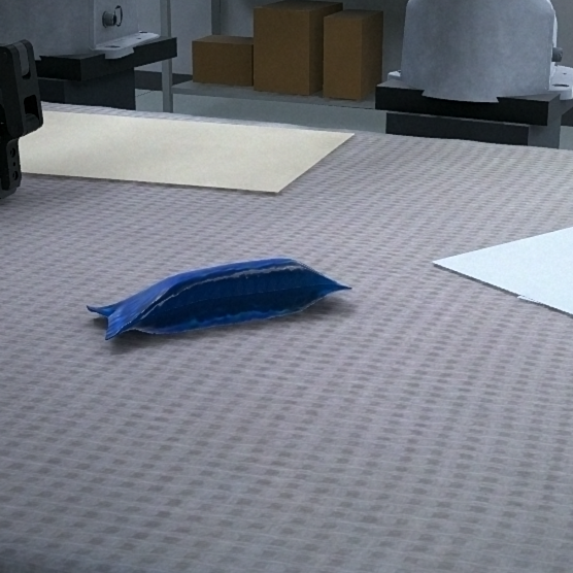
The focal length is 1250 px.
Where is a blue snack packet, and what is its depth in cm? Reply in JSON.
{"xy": [227, 305], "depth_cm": 62.3}
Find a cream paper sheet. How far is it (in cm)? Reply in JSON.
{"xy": [214, 145], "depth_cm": 101.6}
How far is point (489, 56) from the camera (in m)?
1.162
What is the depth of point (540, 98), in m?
1.165
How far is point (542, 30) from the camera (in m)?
1.174
